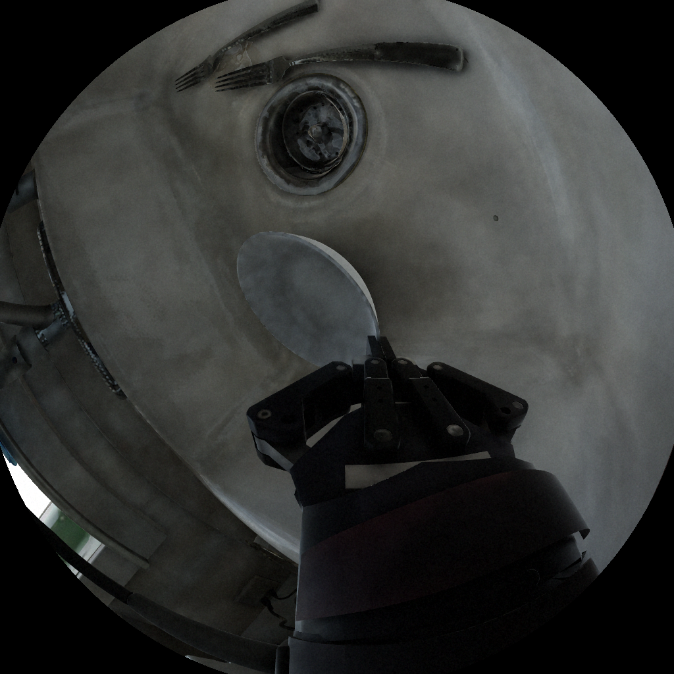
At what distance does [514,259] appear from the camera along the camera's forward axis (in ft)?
0.418

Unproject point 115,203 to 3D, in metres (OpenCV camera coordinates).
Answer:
(-0.253, -0.152, 0.166)

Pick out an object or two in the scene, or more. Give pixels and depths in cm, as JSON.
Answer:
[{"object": "large fork", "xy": [273, 70], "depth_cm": 11.2}, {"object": "faucet", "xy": [64, 316], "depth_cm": 14.3}, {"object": "round dish", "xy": [293, 267], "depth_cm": 19.9}]

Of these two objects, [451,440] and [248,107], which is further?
[248,107]

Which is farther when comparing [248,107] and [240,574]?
[240,574]

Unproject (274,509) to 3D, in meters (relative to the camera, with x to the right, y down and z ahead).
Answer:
(-0.055, 0.153, 0.173)

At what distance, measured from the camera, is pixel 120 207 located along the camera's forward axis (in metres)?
0.171

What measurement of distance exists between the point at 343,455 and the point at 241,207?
252mm

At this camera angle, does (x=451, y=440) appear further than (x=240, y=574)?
No

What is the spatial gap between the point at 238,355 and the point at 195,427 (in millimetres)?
106

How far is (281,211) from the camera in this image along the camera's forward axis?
0.204 m

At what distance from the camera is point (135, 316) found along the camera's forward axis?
0.647ft

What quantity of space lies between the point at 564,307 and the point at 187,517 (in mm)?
629

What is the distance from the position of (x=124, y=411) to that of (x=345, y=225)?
0.417 m

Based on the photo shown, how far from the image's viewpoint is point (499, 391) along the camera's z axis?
3.85 inches

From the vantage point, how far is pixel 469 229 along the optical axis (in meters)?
0.135

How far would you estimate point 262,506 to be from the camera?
18.0 cm

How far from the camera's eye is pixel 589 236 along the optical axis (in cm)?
7.7
